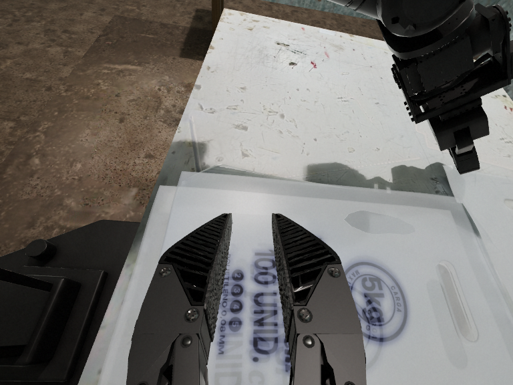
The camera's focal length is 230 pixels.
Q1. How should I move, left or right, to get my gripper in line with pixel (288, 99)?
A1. Right.

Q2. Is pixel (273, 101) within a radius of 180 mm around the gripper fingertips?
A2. No.

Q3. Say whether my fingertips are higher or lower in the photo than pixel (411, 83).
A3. Lower.

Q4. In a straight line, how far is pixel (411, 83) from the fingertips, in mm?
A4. 267 mm.

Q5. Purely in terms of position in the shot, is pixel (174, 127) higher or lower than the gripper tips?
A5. Higher.

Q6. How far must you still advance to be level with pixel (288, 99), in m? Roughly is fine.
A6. 0.39 m.

